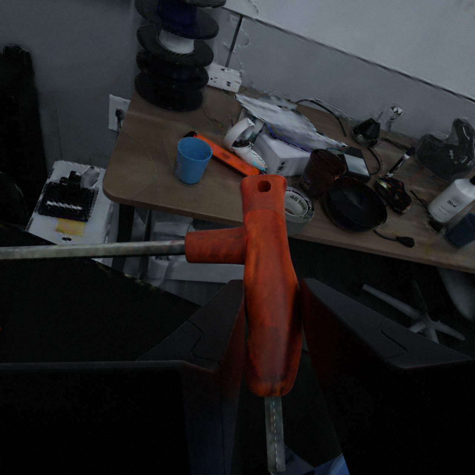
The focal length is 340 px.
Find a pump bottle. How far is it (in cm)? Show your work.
Position in the image: (444, 212)
Edges: (446, 187), (463, 208)
Apparent size = √((463 − 446)² + (208 − 187)²) = 27 px
Physical size ≈ 7.5 cm
Distance from the camera = focal length × physical size / apparent size = 340 × 7.5 / 27 = 94.4 cm
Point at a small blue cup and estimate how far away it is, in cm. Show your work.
Position in the image: (188, 173)
Edges: (191, 185), (196, 137)
Apparent size = √((196 − 191)² + (185 − 137)²) = 48 px
Physical size ≈ 10.6 cm
Distance from the camera = focal length × physical size / apparent size = 340 × 10.6 / 48 = 75.1 cm
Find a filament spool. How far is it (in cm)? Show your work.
Position in the image: (169, 73)
Edges: (136, 56), (208, 77)
Apparent size = √((208 − 136)² + (77 − 56)²) = 75 px
Physical size ≈ 20.0 cm
Distance from the camera = focal length × physical size / apparent size = 340 × 20.0 / 75 = 90.7 cm
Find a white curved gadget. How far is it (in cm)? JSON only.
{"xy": [253, 159], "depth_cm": 85.7}
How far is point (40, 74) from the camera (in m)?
1.14
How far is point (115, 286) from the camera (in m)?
0.32
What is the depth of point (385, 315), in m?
1.69
